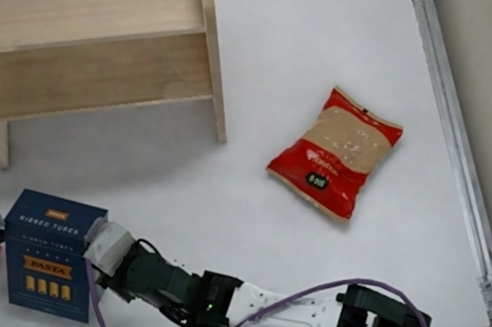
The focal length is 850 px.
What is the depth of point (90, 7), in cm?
114.0
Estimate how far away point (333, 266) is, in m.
1.453
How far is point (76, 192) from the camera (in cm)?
148.2
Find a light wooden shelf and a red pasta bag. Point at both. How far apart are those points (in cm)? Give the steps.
Light wooden shelf: at (60, 33), depth ≈ 112.2 cm
Red pasta bag: at (358, 144), depth ≈ 147.6 cm
Gap across the image ≈ 44.2 cm
Depth gap = 147.6 - 112.2 = 35.4 cm
Total distance = sqrt(gap across the image^2 + depth gap^2) = sqrt(44.2^2 + 35.4^2) = 56.6 cm
